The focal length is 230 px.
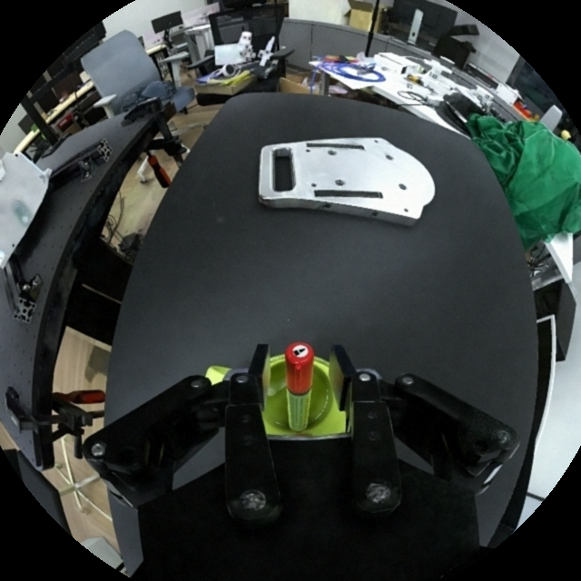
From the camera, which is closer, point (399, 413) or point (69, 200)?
point (399, 413)

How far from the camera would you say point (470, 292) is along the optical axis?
0.844 ft

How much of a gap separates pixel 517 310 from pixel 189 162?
63.6 cm

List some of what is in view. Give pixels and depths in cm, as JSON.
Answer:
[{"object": "silver metal plate", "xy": [339, 186], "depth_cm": 28.5}, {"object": "marker", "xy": [297, 426], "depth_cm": 18.2}]

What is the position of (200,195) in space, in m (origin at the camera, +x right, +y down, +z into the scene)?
(-0.139, -0.146, 0.309)

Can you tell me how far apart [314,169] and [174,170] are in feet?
5.051

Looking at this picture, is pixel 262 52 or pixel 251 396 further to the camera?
pixel 262 52

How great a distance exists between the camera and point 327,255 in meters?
0.274

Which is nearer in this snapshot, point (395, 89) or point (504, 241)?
point (504, 241)

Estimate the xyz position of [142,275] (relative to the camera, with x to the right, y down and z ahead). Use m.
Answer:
(-0.205, -0.021, 0.270)

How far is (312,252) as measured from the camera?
275mm

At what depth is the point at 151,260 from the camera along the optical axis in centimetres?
27.6

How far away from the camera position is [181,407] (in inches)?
2.62

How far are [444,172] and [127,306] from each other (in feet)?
1.939

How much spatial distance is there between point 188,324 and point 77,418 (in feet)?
0.744

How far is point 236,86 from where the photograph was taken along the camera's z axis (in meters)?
0.873

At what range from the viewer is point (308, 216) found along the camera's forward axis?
29.2 centimetres

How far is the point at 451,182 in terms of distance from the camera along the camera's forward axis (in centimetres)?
32.4
